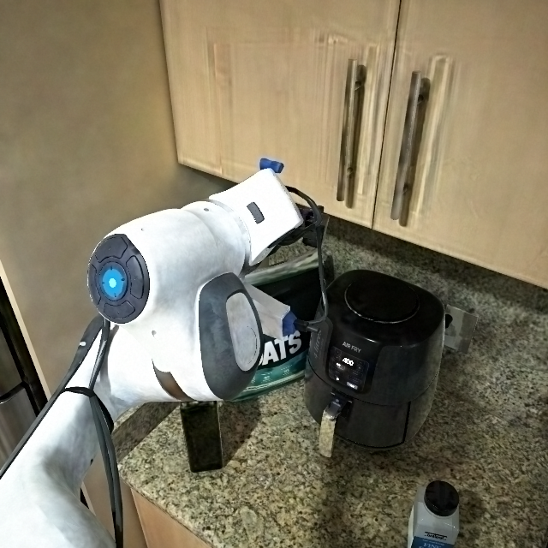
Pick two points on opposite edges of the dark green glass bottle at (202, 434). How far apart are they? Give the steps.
Real size ≈ 7.3 cm
Edges: (184, 437), (220, 433)
Size in the image = √((220 − 184)² + (437 − 433)²) = 36 px
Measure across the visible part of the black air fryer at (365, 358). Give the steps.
Real size ≈ 27.4 cm
Edges: (309, 347), (438, 373)
Size in the image = √((438 − 309)² + (373 − 347)²) = 132 px
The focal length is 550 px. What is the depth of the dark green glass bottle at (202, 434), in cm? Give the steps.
Distance = focal length × real size ÷ size in the image = 550 × 7.3 ÷ 36 = 111.5 cm
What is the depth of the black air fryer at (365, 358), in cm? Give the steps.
Distance = focal length × real size ÷ size in the image = 550 × 27.4 ÷ 132 = 114.2 cm
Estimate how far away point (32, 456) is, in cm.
42.2
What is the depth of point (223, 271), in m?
0.494
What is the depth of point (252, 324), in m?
0.497
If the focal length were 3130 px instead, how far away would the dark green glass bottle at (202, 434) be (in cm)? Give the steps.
Distance = focal length × real size ÷ size in the image = 3130 × 7.3 ÷ 36 = 634.7 cm
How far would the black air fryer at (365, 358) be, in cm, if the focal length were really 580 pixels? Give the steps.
Distance = focal length × real size ÷ size in the image = 580 × 27.4 ÷ 132 = 120.4 cm
